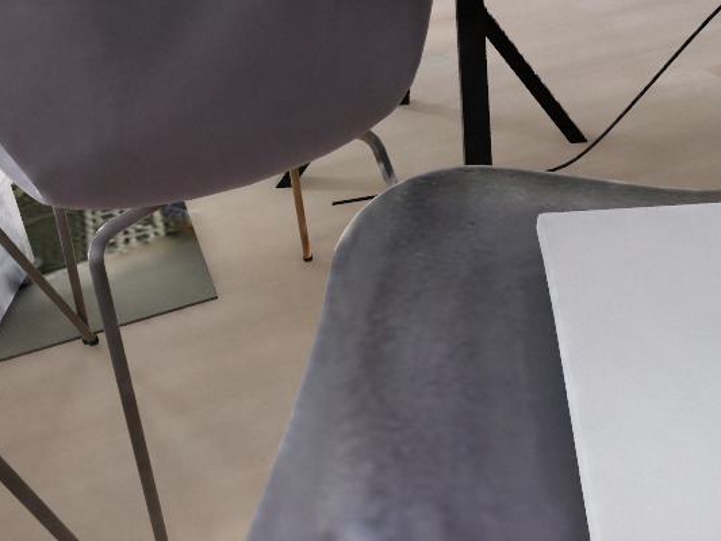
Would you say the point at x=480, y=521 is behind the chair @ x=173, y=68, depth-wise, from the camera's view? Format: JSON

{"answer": false}

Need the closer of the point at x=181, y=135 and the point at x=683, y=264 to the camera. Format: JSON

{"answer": "point at x=683, y=264"}

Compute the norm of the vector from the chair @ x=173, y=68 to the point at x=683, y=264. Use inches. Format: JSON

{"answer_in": 14.5}

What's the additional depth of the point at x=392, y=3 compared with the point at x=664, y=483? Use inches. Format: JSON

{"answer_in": 10.0}

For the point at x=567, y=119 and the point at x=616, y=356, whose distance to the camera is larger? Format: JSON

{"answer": "point at x=567, y=119"}

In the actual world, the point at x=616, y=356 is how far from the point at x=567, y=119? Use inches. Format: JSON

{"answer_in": 49.6}

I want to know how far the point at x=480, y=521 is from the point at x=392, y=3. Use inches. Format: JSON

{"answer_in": 16.4}

